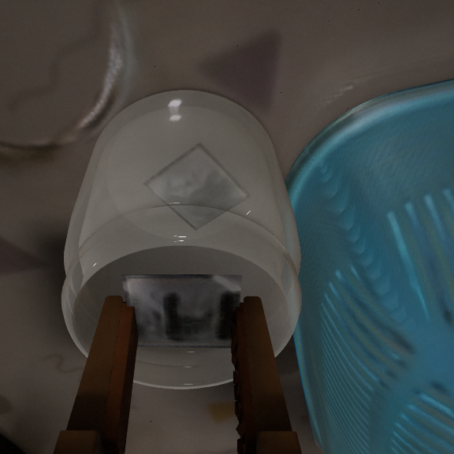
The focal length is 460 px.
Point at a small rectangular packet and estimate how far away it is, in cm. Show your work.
Location: (207, 312)
Edges: (134, 311), (233, 311)
Size in the image = 233 - 134 = 99 px
Actual size ≈ 2.4 cm
Depth = focal length · actual size / size in the image = 460 · 2.4 / 99 = 11.2 cm
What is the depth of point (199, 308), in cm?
11.0
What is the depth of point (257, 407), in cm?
9.3
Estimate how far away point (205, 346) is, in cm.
12.4
